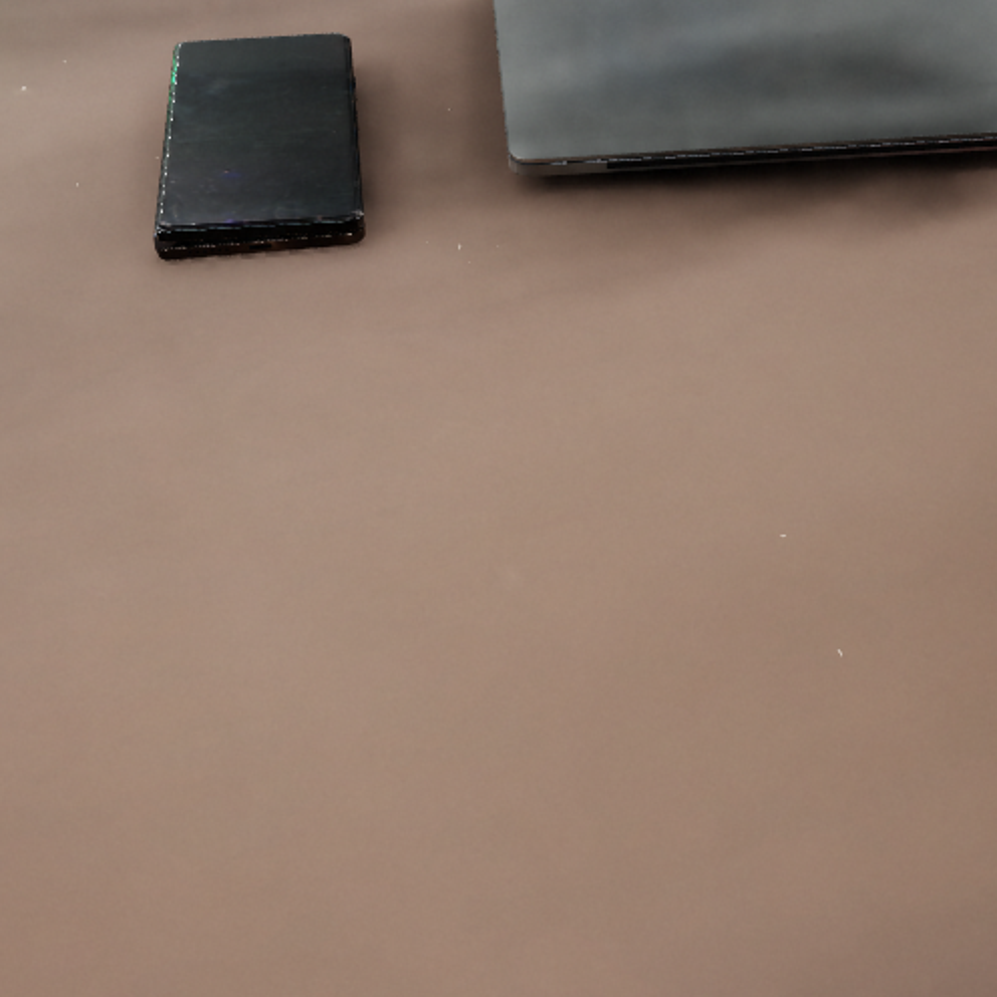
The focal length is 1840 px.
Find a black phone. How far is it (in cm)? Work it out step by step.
Pixel: (230, 173)
Edges: (162, 151), (357, 138)
Size in pixels = sqrt((357 - 162)^2 + (151 - 138)^2) = 195 px
True size: about 7.0 cm
Depth = focal length * true size / size in pixels = 1840 * 7.0 / 195 = 66.1 cm
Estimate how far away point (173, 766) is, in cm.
42.3
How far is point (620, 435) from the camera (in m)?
0.52
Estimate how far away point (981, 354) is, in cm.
53.7
